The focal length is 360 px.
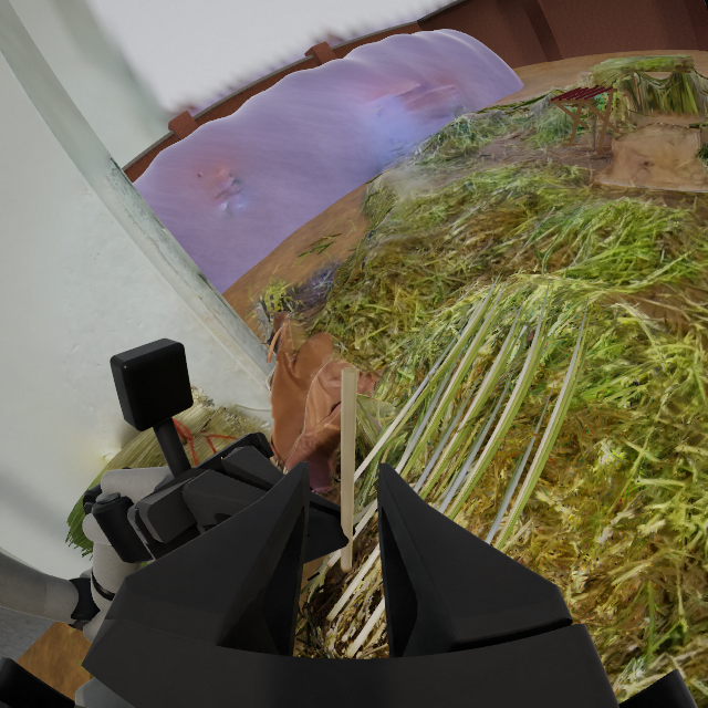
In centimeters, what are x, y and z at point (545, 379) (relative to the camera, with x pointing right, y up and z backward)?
(22.9, -3.1, -38.2)

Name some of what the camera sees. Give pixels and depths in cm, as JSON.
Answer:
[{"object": "long white stalk", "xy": [346, 459], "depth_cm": 11.7}]

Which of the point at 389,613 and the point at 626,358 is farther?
the point at 626,358

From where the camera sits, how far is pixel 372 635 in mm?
266

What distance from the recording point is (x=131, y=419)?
0.167 m

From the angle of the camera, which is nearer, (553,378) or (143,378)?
(143,378)

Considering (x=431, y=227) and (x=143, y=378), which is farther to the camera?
(x=431, y=227)

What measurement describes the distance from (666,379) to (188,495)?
62.4 centimetres

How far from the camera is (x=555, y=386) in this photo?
1.232 ft

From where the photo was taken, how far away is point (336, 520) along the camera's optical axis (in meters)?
0.130

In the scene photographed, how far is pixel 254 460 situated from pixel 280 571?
0.300 feet

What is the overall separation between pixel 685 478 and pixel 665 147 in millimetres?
1354

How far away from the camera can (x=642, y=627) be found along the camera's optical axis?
242 millimetres

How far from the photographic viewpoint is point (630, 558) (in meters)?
0.288

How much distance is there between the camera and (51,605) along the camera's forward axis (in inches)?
10.09

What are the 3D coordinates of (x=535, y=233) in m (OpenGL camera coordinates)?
(0.476, 0.314, -0.810)

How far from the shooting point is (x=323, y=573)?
34.8 cm

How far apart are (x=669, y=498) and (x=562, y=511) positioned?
7.60 inches
